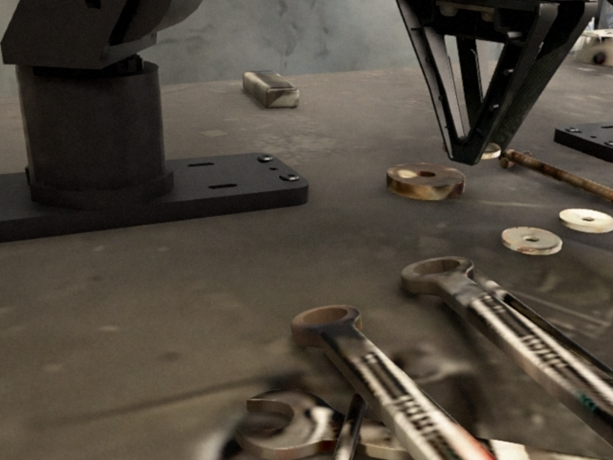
(1) how much behind the point at (79, 212) is the point at (598, 50)
(1) 0.53 m (2) 0.98 m (3) 3.42 m (4) 1.84 m
Solution: 1
(2) In this picture, how far from the camera is the point at (216, 125)?
(1) 2.35 m (2) 1.12 m (3) 4.95 m (4) 0.53 m
Solution: 4
(3) How far away does the rusty metal rod at pixel (589, 186) sit from the point where this was shot?
(1) 0.71 m (2) 0.39 m
Solution: 2
(4) does the point at (403, 332) exceed 0.4 m in distance from the camera
(1) Yes (2) No
Solution: 2
(5) Guess how far the point at (527, 239) is from the lens.
(1) 0.33 m (2) 0.57 m (3) 0.96 m (4) 0.20 m
Solution: 1
(6) What's the depth to the point at (243, 247)?
(1) 0.21 m (2) 0.32 m (3) 0.13 m
Solution: 2
